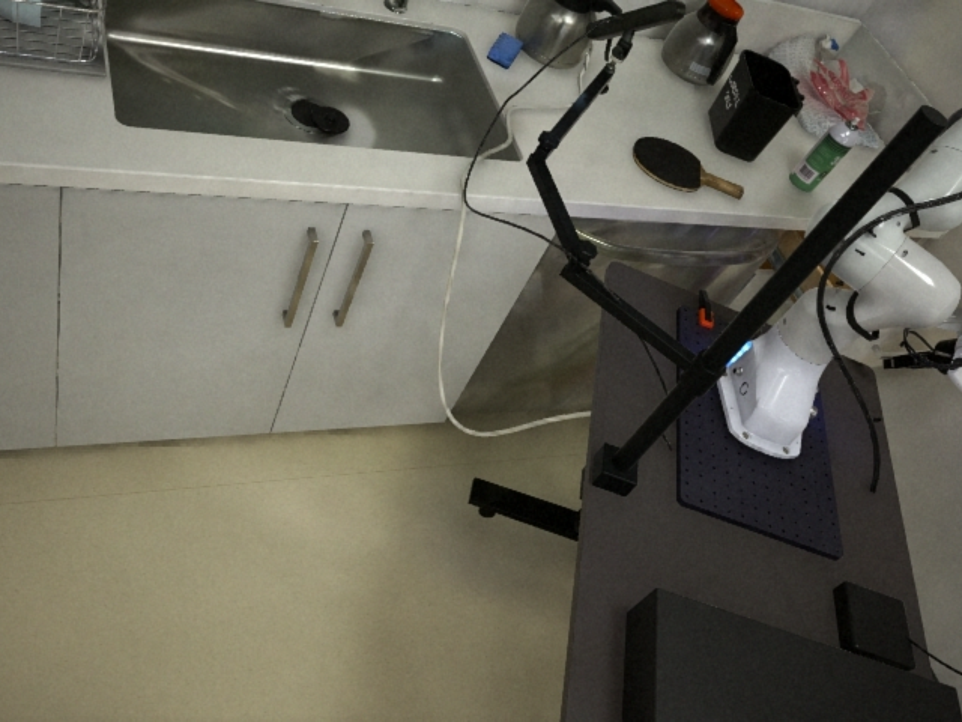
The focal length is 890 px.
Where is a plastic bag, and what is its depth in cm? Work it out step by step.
Pixel: (831, 74)
Opposite edges: (810, 66), (879, 113)
Apparent size = sqrt((879 - 810)**2 + (113 - 66)**2) = 83 px
Physical size ~ 21.4 cm
Distance from the camera = focal length * physical size / apparent size = 890 * 21.4 / 83 = 229.5 cm
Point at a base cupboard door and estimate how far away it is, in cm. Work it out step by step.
Pixel: (178, 304)
Opposite edges: (58, 316), (305, 326)
Apparent size = sqrt((305 - 58)**2 + (326 - 316)**2) = 247 px
Physical size ~ 43.4 cm
Distance from the camera = focal length * physical size / apparent size = 890 * 43.4 / 247 = 156.4 cm
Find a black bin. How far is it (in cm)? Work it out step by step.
Pixel: (761, 86)
Opposite edges: (729, 154), (781, 63)
Apparent size = sqrt((781 - 729)**2 + (154 - 63)**2) = 105 px
Physical size ~ 24.5 cm
Distance from the camera = focal length * physical size / apparent size = 890 * 24.5 / 105 = 207.7 cm
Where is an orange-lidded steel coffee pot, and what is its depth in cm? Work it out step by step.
Pixel: (705, 57)
Opposite edges: (674, 27), (730, 62)
Apparent size = sqrt((730 - 674)**2 + (62 - 27)**2) = 66 px
Physical size ~ 15.8 cm
Distance from the camera = focal length * physical size / apparent size = 890 * 15.8 / 66 = 213.1 cm
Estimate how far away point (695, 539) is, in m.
1.389
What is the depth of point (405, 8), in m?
1.866
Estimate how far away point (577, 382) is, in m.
2.319
